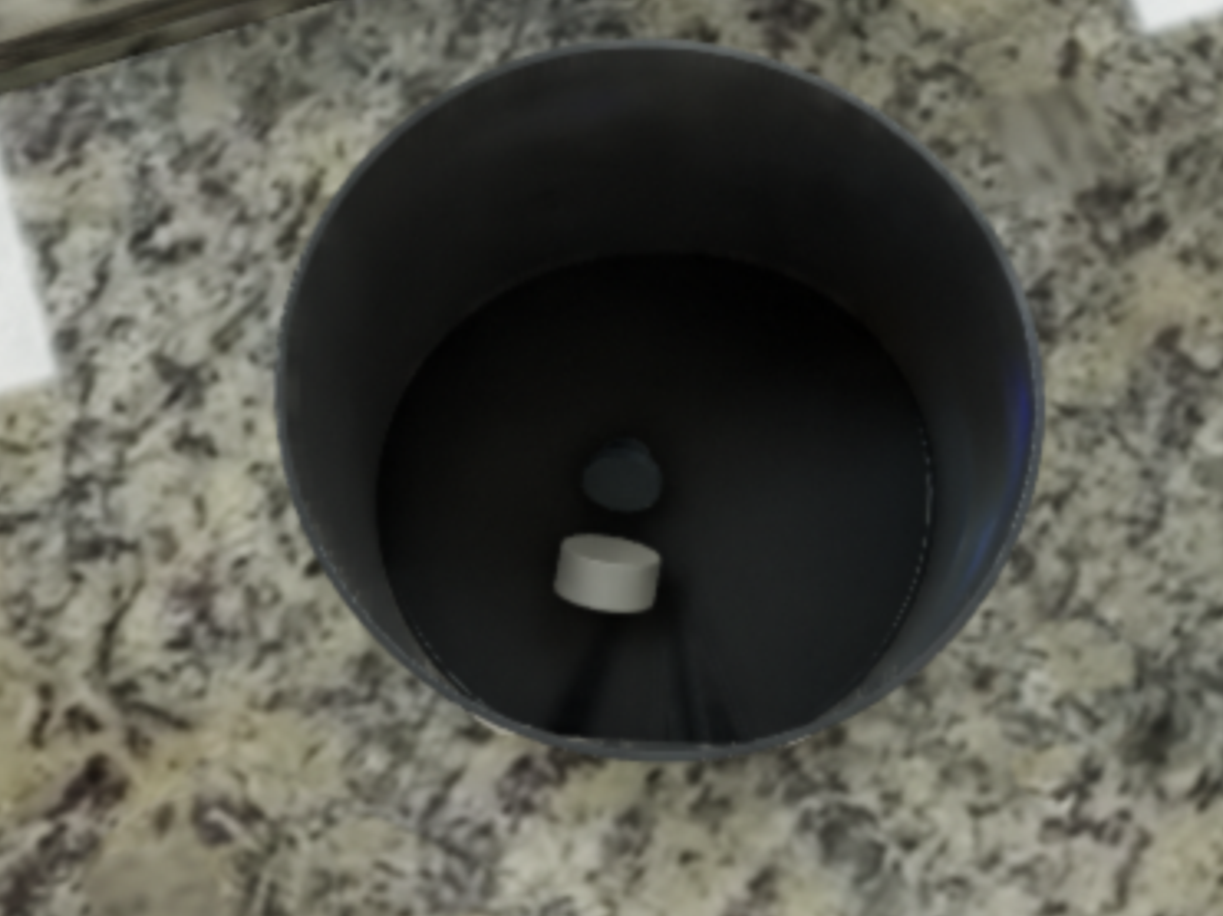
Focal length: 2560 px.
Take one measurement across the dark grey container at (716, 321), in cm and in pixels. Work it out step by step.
Physical size: about 14.3 cm
Opposite edges: (273, 400), (1044, 400)
Apparent size = 1044 - 273 = 771 px
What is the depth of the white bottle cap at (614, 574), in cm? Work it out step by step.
Physical size: about 2.3 cm
Opposite edges: (557, 565), (655, 581)
Apparent size = sqrt((655 - 557)^2 + (581 - 565)^2) = 99 px
Distance = focal length * physical size / apparent size = 2560 * 2.3 / 99 = 59.5 cm
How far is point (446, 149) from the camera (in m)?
0.492
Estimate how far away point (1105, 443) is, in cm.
61.8
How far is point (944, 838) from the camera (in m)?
0.601
